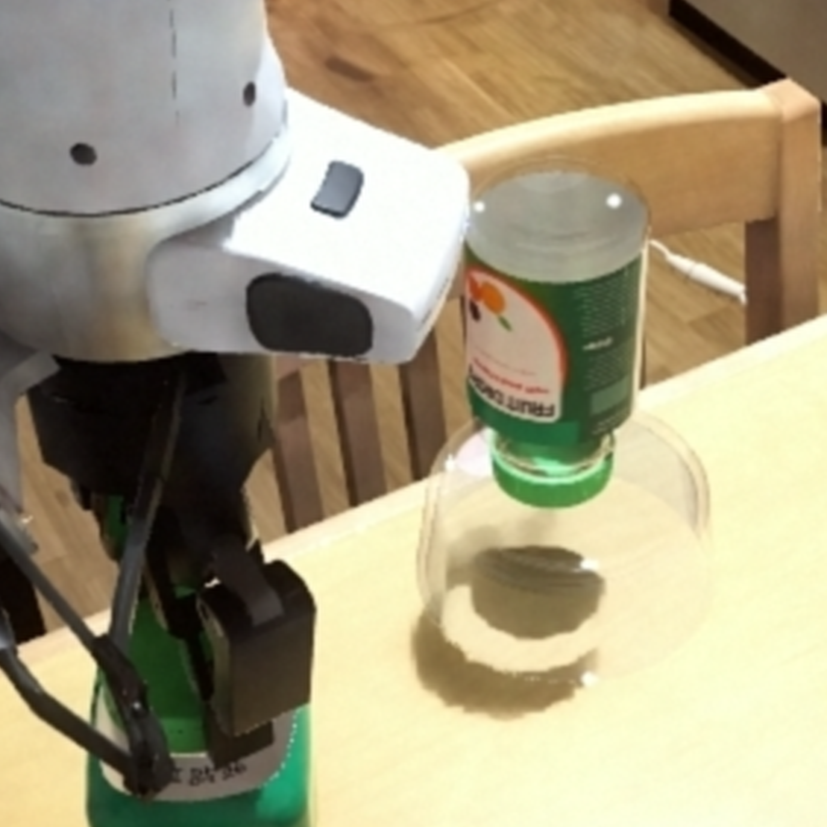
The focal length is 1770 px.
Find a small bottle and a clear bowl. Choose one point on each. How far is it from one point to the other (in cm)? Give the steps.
Small bottle: at (523, 341), depth ≈ 76.1 cm
Clear bowl: at (634, 602), depth ≈ 82.2 cm
Offset across the image ≈ 13.2 cm
Depth offset = 82.2 − 76.1 = 6.1 cm
Total distance = √(offset across the image² + depth offset²) = √(13.2² + 6.1²) = 14.5 cm
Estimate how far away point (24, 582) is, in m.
1.339
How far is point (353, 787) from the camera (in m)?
0.816
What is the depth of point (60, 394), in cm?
47.1
